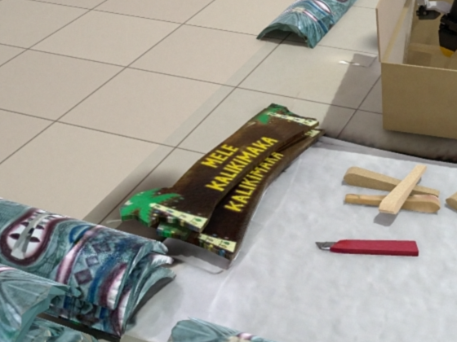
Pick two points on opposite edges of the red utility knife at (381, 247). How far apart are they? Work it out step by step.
True span ≈ 16.9 cm
Endpoints: (317, 246), (417, 248)
Apparent span = sqrt((417 - 317)^2 + (248 - 246)^2) = 100 px
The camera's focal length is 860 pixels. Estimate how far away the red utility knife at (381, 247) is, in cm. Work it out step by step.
Distance = focal length * true span / apparent span = 860 * 16.9 / 100 = 145.3 cm
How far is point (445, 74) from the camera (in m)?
1.639
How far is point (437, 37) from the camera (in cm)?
206.8
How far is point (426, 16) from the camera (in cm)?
193.3
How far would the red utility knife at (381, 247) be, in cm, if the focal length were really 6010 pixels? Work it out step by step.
Distance = focal length * true span / apparent span = 6010 * 16.9 / 100 = 1015.7 cm
